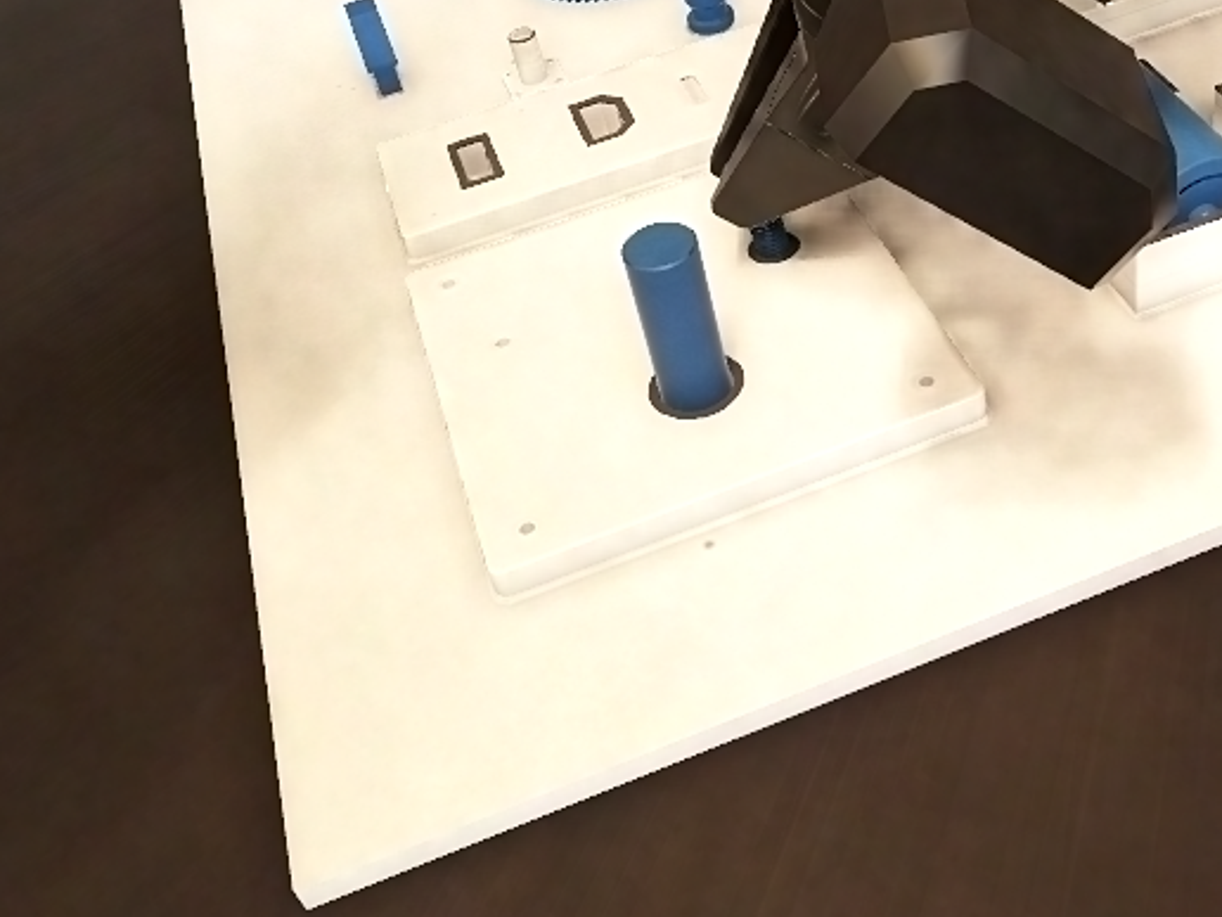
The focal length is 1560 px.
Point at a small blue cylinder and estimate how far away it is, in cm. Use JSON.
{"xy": [692, 325], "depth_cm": 32.6}
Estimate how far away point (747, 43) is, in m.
0.453
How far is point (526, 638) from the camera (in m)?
0.312
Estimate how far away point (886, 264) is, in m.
0.369
